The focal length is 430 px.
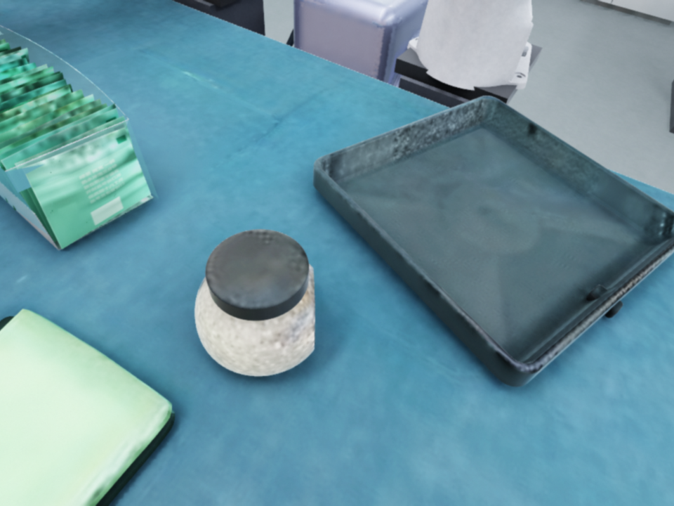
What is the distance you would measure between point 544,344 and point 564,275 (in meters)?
0.096

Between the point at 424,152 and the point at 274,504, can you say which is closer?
the point at 274,504

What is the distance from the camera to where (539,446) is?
29.2 centimetres

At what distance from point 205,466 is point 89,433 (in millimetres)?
72

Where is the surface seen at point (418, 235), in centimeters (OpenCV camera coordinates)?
(8.0, -1.8, 41.3)

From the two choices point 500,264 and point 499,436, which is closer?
point 499,436

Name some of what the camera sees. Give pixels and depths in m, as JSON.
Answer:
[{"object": "clear box", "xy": [135, 180], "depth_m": 0.393}, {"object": "green tea sachet", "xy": [84, 188], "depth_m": 0.358}, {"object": "black rectangular tray", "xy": [492, 240], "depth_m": 0.415}]

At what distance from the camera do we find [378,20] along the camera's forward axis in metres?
0.712

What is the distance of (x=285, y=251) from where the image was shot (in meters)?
0.286

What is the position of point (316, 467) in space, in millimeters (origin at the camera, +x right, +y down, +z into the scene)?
(-12, 139, 277)

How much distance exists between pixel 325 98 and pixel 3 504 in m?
0.498

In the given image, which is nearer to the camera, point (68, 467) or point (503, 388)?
point (68, 467)

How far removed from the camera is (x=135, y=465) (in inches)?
10.51

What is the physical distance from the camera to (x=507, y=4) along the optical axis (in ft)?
1.685

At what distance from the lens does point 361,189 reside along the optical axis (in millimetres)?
450

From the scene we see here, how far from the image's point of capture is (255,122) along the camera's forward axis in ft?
1.698

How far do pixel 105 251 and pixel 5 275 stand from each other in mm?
73

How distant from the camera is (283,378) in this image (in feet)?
1.031
